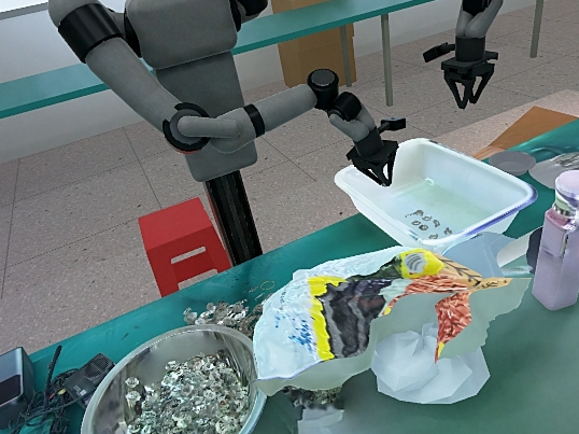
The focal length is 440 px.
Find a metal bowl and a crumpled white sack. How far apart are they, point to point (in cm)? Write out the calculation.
Metal bowl: pixel (146, 365), depth ≈ 73.7 cm
Crumpled white sack: pixel (436, 297), depth ≈ 63.2 cm
Offset in the image plane ≈ 47.0 cm
Depth offset = 73.7 - 63.2 = 10.5 cm
Total distance = √(offset in the image plane² + depth offset²) = √(47.0² + 10.5²) = 48.2 cm
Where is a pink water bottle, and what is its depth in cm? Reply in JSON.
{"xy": [576, 225], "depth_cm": 64.9}
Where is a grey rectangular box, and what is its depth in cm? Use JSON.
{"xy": [19, 376], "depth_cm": 76.5}
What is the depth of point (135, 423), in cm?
68.0
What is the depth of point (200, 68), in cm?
94.5
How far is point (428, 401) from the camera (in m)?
0.626
